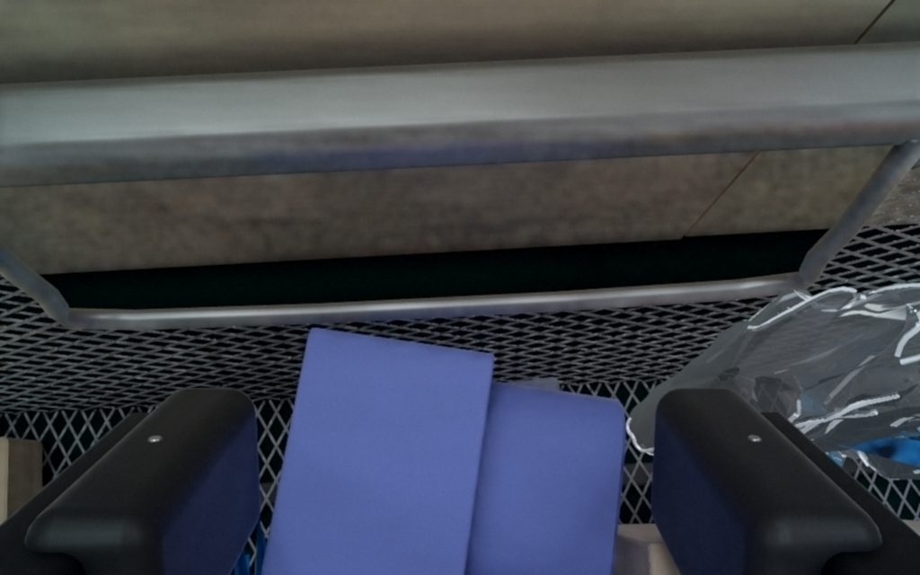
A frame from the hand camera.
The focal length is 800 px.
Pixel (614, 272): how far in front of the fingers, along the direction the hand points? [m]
0.063 m
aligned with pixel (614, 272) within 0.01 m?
no
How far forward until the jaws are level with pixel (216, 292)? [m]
0.061 m
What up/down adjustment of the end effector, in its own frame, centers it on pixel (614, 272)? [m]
up 0.010 m
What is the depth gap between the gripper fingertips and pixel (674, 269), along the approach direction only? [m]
0.063 m
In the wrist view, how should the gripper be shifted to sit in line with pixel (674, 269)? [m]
right 0.042 m, up 0.011 m
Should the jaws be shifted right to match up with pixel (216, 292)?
no
